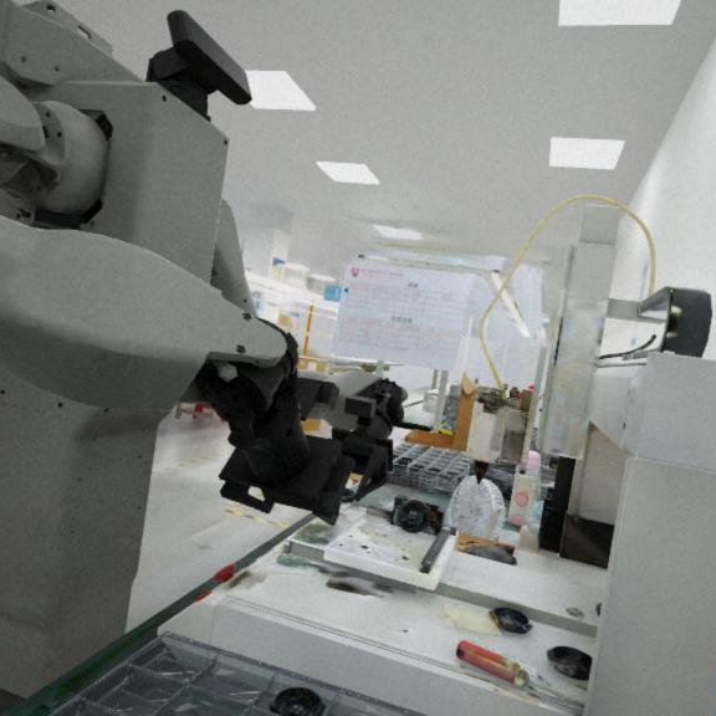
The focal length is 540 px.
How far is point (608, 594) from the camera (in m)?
0.476
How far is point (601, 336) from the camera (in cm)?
80.5
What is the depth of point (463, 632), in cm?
62.7
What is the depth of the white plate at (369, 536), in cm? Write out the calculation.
Physical size ~ 15.5 cm
Opposite edges: (349, 526), (449, 557)
Size in the image = sqrt((449 - 349)**2 + (557 - 526)**2) = 105 px
Depth = focal length * physical size / size in the image = 540 * 15.5 / 105 = 79.7 cm
